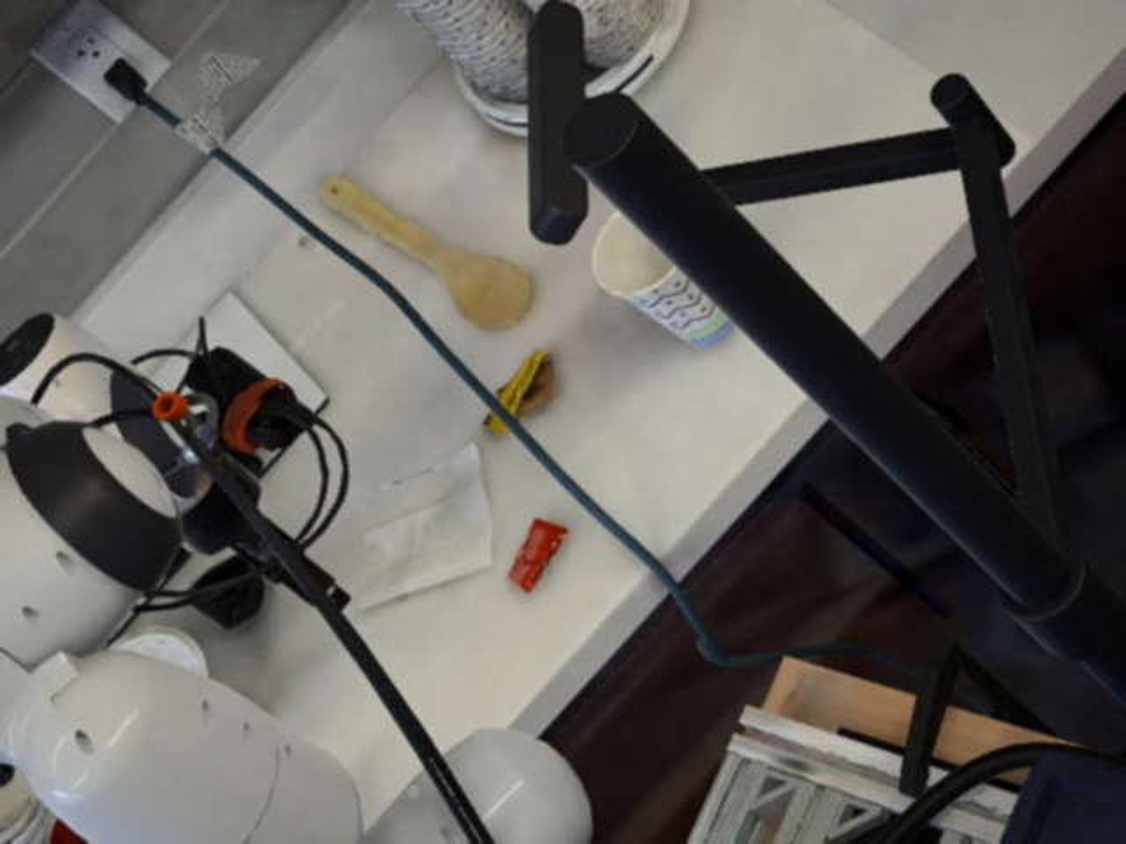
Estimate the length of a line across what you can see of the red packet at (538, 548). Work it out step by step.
Physical span ≈ 5.5 cm
Edges: (519, 584), (552, 524)
Span in the image = √((552 - 519)² + (584 - 524)²) = 68 px
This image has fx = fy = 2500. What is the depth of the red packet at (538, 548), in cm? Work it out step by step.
Distance from the camera = focal length × physical span / span in the image = 2500 × 5.5 / 68 = 202.2 cm
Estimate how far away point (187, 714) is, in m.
1.298
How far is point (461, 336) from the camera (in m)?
2.121
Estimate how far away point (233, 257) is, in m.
2.289
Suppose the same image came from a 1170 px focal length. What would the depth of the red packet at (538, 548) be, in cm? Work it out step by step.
Distance from the camera = focal length × physical span / span in the image = 1170 × 5.5 / 68 = 94.6 cm
